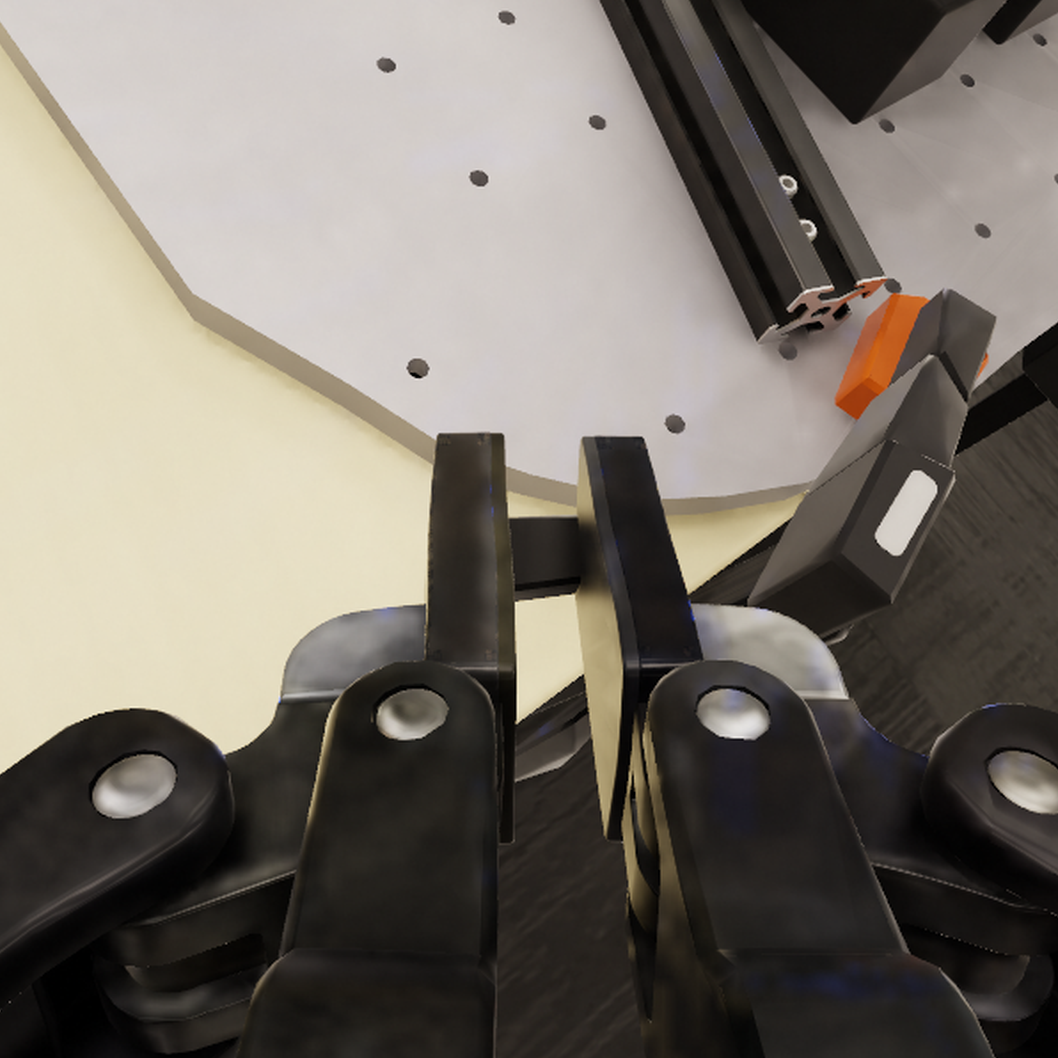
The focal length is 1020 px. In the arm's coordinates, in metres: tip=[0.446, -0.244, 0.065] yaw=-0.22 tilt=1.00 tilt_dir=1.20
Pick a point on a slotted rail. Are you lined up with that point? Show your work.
Slotted rail: at (698, 34)
Where the gripper would land if lowered vertically: (396, 701)
Gap right in the picture: about 0.070 m
Gap up in the picture: about 0.168 m
Picture right, in the arm's axes = (cos(yaw), sin(yaw)) = (cos(-0.22), sin(-0.22)) = (0.976, -0.218)
Picture up, in the arm's axes = (-sin(yaw), cos(yaw)) = (0.218, 0.976)
Move = gap right * picture right + gap up * picture up = 0.070 * (0.976, -0.218) + 0.168 * (0.218, 0.976) = (0.105, 0.149) m
New position = tip + move = (0.446, -0.244) + (0.105, 0.149) = (0.551, -0.095) m
Distance to move = sqrt(0.105^2 + 0.149^2) = 0.182 m
Lined up (within 0.02 m)? 0.182 >= 0.02, so no
